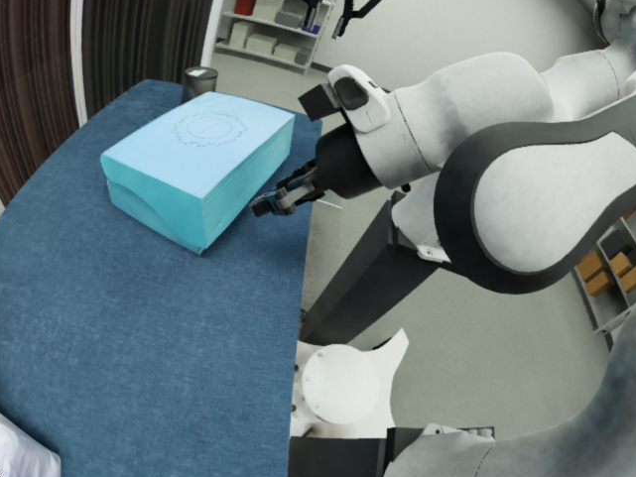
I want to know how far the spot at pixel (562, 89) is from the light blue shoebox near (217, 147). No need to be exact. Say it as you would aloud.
Twenty inches.
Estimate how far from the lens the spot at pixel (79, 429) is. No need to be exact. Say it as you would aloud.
Eight inches.
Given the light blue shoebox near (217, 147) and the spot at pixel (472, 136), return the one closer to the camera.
The spot at pixel (472, 136).
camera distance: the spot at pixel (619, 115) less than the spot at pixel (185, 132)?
Yes.
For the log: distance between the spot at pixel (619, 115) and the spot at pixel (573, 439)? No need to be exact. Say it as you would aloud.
Eight inches.
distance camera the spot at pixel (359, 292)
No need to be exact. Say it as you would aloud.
Twenty-seven inches.
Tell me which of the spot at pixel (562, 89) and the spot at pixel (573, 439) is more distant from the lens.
The spot at pixel (562, 89).
